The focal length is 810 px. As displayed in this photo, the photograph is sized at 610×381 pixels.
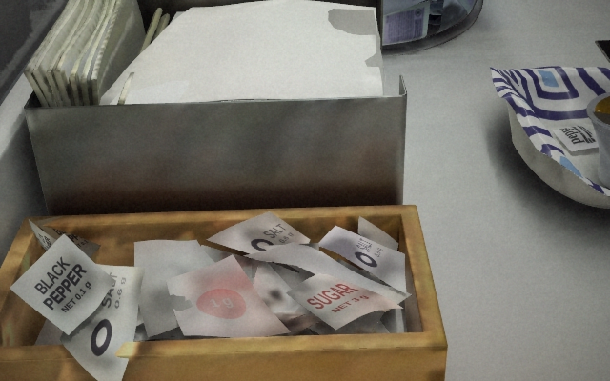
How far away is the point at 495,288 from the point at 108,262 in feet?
0.624

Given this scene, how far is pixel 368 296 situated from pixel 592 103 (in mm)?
226

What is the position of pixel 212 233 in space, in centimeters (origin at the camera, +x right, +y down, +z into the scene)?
(-4.2, 1.9, 36.2)

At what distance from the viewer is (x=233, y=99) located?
356 mm

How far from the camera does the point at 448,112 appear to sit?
56.0cm

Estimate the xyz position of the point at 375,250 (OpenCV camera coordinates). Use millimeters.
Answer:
(29, 25, 337)

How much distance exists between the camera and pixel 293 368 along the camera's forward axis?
0.294 metres

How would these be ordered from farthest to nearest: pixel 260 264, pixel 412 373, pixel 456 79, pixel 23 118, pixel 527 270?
1. pixel 456 79
2. pixel 527 270
3. pixel 23 118
4. pixel 260 264
5. pixel 412 373

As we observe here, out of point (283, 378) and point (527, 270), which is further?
point (527, 270)

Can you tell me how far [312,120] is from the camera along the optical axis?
1.143ft

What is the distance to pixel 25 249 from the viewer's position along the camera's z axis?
344 millimetres

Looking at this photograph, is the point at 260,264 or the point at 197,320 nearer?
the point at 197,320

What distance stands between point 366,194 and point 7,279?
159 millimetres

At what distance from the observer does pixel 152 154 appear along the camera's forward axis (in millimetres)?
356

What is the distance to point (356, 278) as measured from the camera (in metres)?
0.328

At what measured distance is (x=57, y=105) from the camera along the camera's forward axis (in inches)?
13.86

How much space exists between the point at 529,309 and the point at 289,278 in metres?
0.129

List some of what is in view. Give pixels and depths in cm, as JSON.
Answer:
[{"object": "small paper packet", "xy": [583, 135], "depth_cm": 51.5}, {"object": "white packet", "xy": [154, 304], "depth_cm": 31.7}, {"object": "salt packet", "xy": [264, 231], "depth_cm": 35.1}, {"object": "sugar packet", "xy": [330, 301], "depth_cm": 31.6}]
